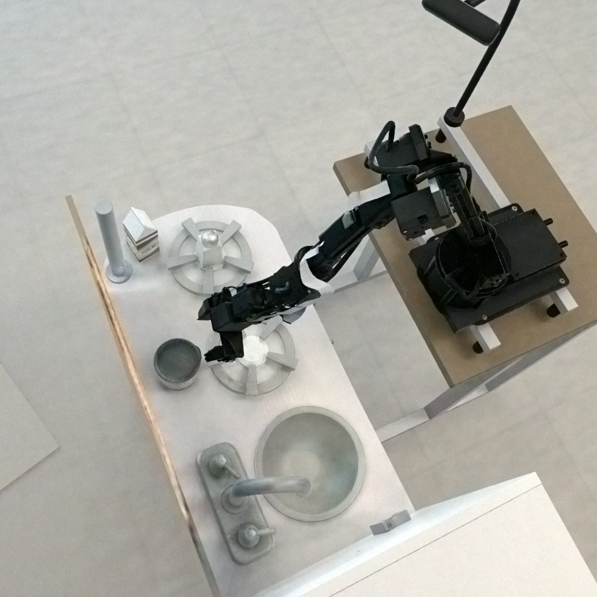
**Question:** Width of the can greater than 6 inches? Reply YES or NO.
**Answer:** NO

